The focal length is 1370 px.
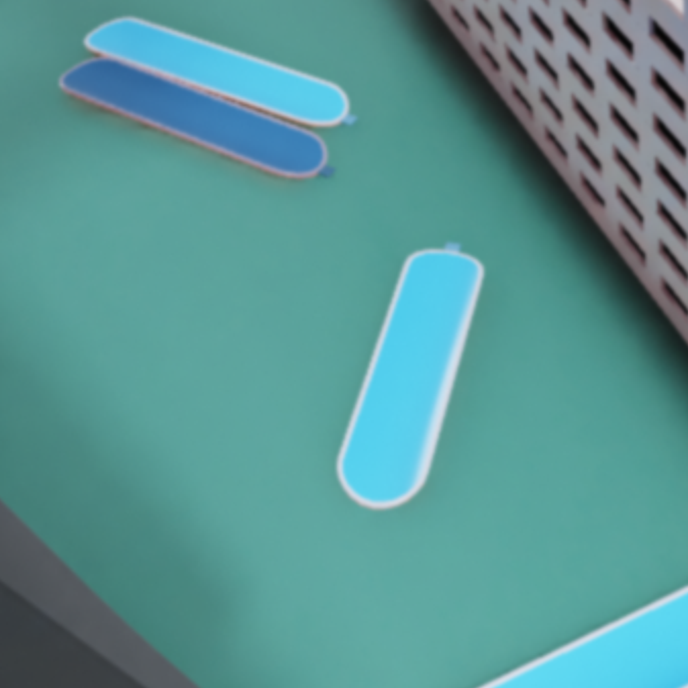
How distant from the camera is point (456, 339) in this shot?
0.24m

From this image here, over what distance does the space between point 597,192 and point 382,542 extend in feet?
0.29

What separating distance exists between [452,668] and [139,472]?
60 mm

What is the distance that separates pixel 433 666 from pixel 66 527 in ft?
0.20

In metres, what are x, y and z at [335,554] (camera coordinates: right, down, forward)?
(-0.001, 0.032, 0.206)

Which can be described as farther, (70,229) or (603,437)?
(70,229)

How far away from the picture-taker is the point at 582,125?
248mm

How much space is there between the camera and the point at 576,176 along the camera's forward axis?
262 millimetres

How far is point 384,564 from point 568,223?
88mm

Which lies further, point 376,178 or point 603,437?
point 376,178

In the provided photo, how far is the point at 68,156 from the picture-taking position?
10.93 inches

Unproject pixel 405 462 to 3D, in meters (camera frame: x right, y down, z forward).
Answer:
(0.010, 0.019, 0.217)

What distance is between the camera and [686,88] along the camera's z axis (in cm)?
19.8

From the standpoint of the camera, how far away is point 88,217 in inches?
10.40

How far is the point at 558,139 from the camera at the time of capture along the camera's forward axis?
0.868ft

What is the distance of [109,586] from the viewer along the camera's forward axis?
0.20 meters
